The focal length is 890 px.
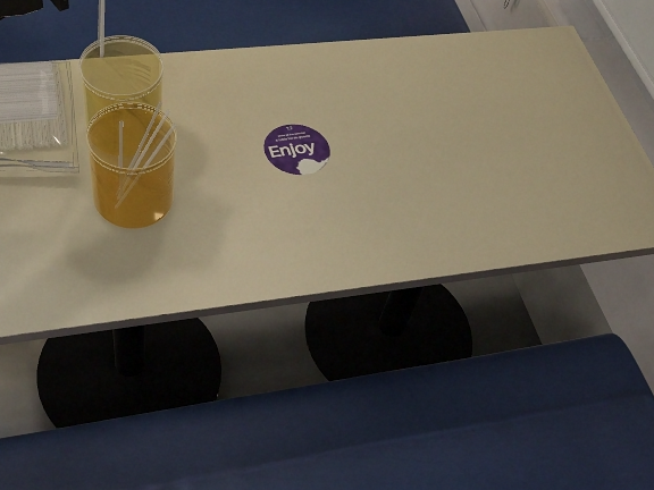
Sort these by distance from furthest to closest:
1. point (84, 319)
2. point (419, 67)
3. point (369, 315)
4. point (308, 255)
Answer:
point (369, 315) > point (419, 67) > point (308, 255) > point (84, 319)

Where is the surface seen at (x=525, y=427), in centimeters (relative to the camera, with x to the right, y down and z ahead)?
(38.4, 35.4, 175.4)

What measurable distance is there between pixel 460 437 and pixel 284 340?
0.708m

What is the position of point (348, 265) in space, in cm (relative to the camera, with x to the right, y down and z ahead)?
(3.6, 3.6, 154.2)

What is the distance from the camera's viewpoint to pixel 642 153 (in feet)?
5.953

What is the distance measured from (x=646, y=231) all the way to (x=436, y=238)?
409 mm

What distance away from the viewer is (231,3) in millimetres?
2349

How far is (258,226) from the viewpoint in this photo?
5.122 ft

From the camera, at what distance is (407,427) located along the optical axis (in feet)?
5.624

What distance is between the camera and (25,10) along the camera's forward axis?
1236 millimetres

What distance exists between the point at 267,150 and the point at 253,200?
12.3 centimetres

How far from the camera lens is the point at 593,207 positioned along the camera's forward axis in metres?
1.710

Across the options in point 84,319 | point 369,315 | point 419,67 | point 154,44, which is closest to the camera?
point 84,319

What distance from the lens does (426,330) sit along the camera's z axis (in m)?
2.376

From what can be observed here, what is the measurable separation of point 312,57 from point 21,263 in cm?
74.0

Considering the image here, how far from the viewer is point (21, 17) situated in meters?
2.202

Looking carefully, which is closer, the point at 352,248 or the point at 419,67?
the point at 352,248

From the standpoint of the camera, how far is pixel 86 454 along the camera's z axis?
158.4 centimetres

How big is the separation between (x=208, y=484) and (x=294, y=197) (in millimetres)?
536

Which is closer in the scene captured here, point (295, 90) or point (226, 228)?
point (226, 228)

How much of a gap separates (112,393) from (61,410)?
0.125 meters

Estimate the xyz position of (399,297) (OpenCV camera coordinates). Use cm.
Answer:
(17.5, 12.9, 218.6)
